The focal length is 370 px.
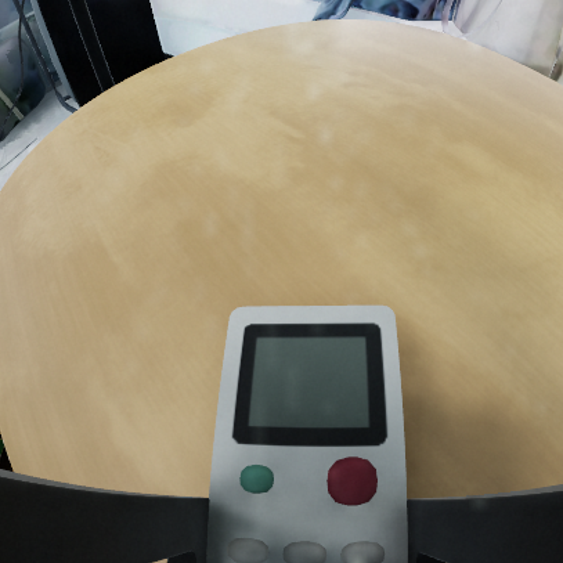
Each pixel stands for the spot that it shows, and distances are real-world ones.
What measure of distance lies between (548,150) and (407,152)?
0.360 feet

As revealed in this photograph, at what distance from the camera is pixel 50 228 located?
0.637 feet

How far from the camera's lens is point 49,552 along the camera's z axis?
22 millimetres

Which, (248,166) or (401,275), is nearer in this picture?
(401,275)

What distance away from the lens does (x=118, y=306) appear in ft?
0.508

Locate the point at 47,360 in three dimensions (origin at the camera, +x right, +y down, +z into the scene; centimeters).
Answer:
(-10.5, 3.3, 14.3)

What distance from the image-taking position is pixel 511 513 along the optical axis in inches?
1.04

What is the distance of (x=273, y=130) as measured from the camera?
8.72 inches

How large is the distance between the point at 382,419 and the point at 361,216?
0.384ft

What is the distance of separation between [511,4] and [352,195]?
43.3cm

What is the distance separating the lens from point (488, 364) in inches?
4.81

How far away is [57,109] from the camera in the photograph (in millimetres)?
1420

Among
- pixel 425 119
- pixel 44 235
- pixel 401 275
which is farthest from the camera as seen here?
pixel 425 119

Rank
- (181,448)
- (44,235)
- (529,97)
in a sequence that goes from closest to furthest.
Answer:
(181,448)
(44,235)
(529,97)

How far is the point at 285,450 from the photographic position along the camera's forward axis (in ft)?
0.230

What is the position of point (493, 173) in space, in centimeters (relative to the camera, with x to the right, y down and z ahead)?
(11.9, -6.4, 18.5)

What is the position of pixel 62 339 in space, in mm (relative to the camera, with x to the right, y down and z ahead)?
(-99, 24, 148)

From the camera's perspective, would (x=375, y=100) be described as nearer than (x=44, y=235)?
No

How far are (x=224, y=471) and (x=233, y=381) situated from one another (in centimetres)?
2.0

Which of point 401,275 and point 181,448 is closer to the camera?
point 181,448

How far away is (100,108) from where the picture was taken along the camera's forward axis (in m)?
0.284

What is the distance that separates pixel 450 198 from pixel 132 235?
162 mm

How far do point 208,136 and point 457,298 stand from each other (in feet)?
0.580
